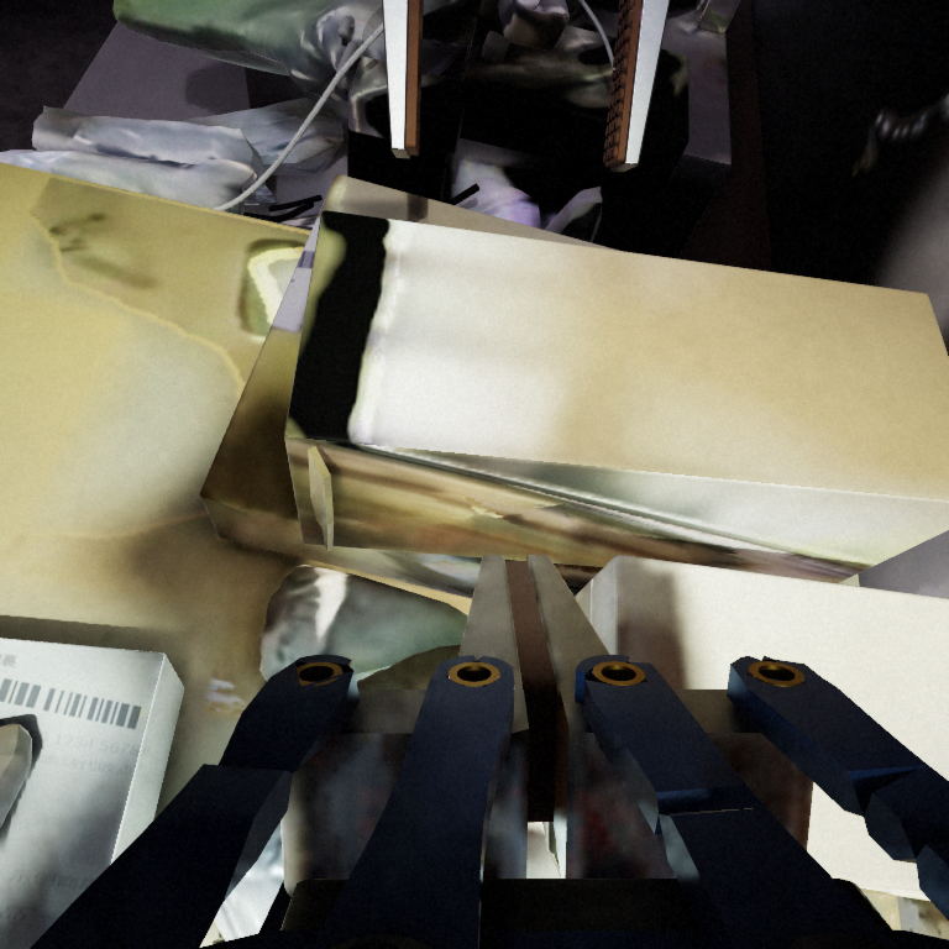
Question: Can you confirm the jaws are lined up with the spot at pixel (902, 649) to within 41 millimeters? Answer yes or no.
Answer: no

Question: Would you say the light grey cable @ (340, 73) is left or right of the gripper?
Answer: left

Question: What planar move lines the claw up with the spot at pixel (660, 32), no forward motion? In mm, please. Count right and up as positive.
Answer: (46, 142)

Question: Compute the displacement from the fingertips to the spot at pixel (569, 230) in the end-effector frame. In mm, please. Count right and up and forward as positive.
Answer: (54, 125, 347)

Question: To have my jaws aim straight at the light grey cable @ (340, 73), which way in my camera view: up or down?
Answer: up

